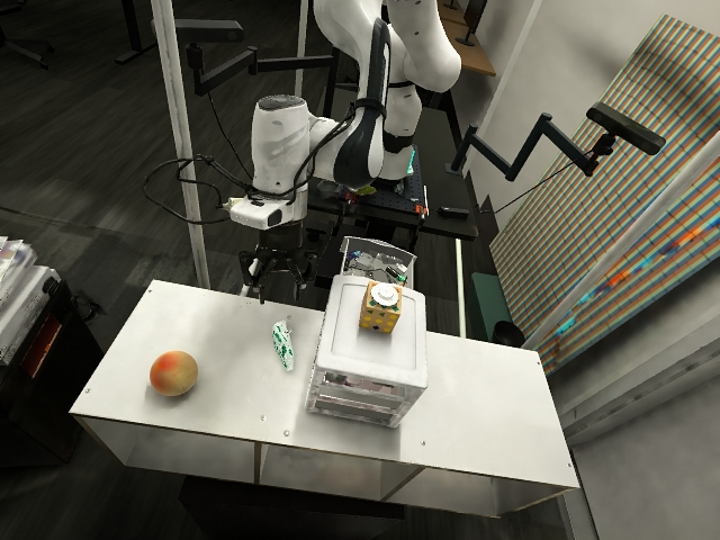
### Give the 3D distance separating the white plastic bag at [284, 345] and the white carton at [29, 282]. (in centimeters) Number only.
77.5

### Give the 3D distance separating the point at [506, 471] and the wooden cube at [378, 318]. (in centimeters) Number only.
39.3

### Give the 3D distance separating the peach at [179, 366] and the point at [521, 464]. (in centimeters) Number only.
65.1

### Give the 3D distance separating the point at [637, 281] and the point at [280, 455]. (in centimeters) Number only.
123.5

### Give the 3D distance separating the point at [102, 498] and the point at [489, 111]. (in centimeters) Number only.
244.9

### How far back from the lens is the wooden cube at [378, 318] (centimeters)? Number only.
59.0

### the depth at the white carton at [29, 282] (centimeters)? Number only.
96.2

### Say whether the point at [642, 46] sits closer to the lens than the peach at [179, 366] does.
no

